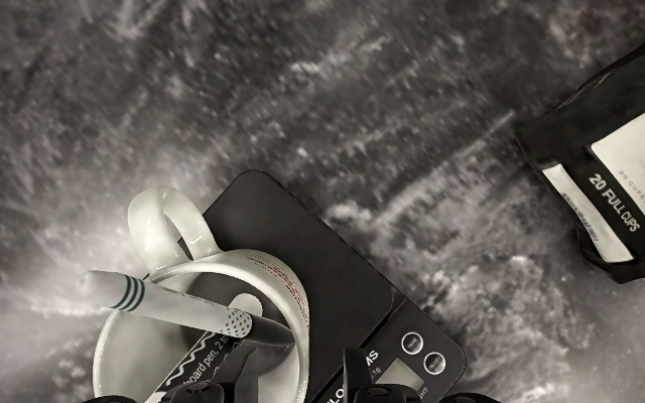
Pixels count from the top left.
I'd like the distance from the camera to the surface at (172, 401). Give it in cm. Leave out the unit.
=> 9.1
What's the distance from my viewpoint to the marker seen at (175, 301)? Give it in cm. Leave out the unit.
=> 15.3
Depth check: which is nearer the camera, the surface at (412, 400) or the surface at (161, 211)?
=> surface at (412, 400)
